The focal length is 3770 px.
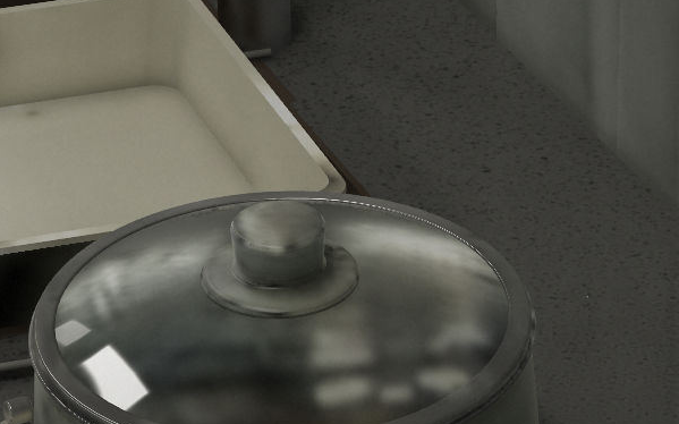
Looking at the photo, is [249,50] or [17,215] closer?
[17,215]

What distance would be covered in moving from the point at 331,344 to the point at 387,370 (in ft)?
0.094

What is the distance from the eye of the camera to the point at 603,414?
192.8cm

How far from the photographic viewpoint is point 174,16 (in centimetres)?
222.8

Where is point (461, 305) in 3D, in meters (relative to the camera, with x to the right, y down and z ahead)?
(0.057, 0.043, 1.748)

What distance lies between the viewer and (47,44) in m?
2.220

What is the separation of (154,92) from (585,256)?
1.028 ft

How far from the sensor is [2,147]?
7.163 feet

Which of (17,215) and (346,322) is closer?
(346,322)

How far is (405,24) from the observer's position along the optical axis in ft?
7.578

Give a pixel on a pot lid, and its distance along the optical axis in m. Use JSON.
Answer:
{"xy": [152, 324], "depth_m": 1.729}

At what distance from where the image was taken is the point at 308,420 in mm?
1677

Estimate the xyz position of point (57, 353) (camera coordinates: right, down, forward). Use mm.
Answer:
(-130, 65, 1735)

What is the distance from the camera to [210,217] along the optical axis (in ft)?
5.982

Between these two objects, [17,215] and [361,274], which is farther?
[17,215]

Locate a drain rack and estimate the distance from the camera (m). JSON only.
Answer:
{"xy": [51, 108], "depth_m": 2.223}

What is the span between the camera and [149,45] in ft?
7.335

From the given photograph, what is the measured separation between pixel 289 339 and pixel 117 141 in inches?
19.62

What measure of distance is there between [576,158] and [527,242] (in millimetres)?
99
